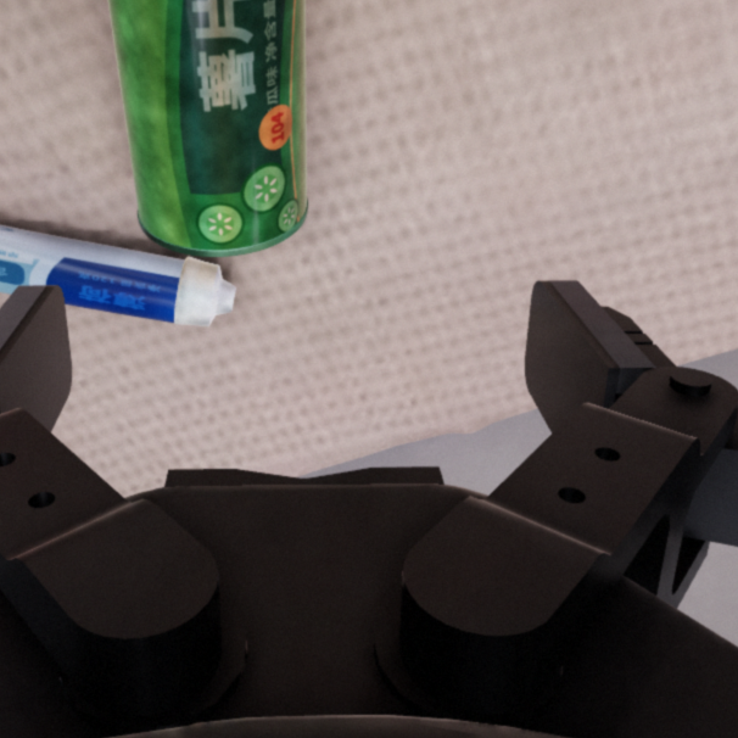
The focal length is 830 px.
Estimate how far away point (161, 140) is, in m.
0.28
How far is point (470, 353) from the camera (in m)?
0.42
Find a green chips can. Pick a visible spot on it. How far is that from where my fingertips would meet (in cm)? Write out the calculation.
Where the fingertips would meet: pixel (297, 318), depth ≈ 15.9 cm
Green chips can: pixel (242, 0), depth ≈ 25.5 cm
Forward = object depth - fingertip depth = 25.5 - 15.9 = 9.6 cm
Right of the fingertips ≈ -1.6 cm
Down from the fingertips ≈ -9.4 cm
Total distance = √(forward² + right² + down²) = √(9.6² + (-1.6)² + (-9.4)²) = 13.5 cm
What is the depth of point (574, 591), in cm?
6.3
